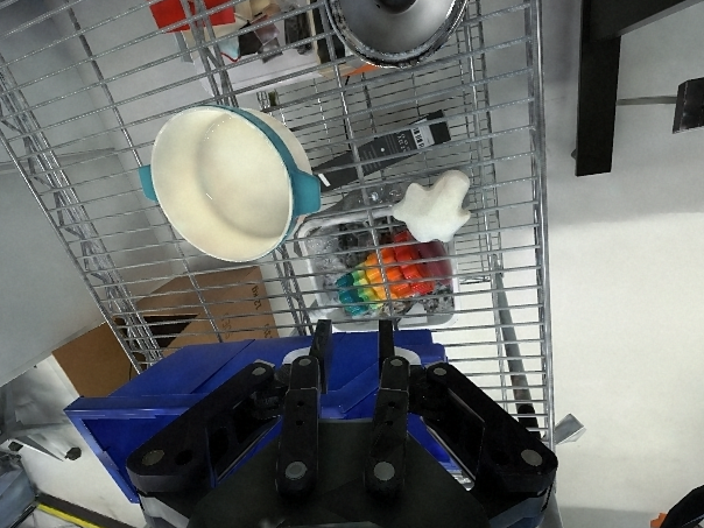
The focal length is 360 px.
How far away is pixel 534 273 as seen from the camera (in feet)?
3.355

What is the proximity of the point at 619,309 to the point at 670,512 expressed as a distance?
3.724ft

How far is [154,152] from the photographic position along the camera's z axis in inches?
11.77

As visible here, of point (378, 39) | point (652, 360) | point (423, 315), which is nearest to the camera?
point (378, 39)

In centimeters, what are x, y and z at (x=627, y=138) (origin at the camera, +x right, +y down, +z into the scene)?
(66.7, -30.2, 83.4)

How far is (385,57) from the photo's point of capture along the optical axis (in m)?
0.254

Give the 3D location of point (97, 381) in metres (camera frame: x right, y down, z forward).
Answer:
(-0.730, 0.342, 1.061)

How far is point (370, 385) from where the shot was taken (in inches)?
10.77

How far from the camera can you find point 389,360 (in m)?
0.155

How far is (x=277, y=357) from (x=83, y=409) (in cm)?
18.2

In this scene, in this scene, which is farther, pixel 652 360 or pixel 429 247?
pixel 652 360

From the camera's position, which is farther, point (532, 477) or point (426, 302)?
point (426, 302)

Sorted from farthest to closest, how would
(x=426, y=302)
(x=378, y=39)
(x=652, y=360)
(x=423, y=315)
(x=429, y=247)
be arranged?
(x=652, y=360)
(x=426, y=302)
(x=429, y=247)
(x=423, y=315)
(x=378, y=39)

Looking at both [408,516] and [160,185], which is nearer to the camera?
[408,516]

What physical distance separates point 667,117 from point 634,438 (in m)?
1.031

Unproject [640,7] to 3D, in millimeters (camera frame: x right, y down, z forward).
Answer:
(434, -384, 524)

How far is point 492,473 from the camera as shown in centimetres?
10.3

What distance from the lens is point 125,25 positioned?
1.064m

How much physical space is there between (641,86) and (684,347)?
0.750 meters

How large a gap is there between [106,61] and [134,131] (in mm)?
196

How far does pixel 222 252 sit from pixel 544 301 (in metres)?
0.300

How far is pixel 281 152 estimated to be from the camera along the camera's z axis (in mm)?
275

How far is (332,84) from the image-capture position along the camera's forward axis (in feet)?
3.191
